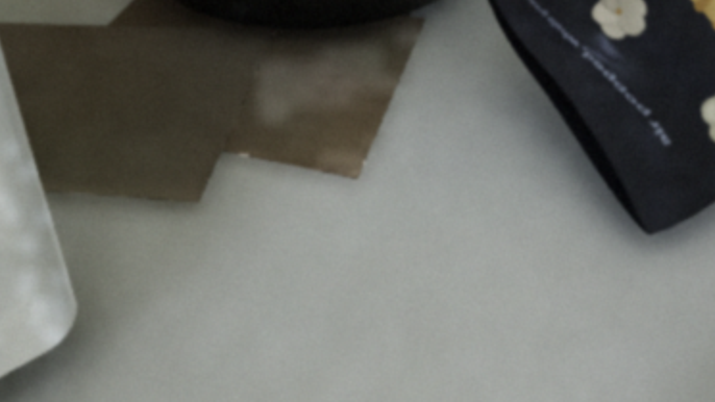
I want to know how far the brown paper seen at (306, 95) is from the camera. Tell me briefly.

It's 271 mm away.

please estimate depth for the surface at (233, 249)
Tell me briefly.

Depth: 215 mm.

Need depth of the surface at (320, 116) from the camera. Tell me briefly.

I'd say 261 mm.

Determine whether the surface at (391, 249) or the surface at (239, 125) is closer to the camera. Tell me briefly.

The surface at (391, 249) is nearer the lens.

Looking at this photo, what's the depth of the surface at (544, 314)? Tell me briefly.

204 mm.

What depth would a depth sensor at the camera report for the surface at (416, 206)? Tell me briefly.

Looks like 232 mm.

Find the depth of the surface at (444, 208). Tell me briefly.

Estimated at 232 mm.

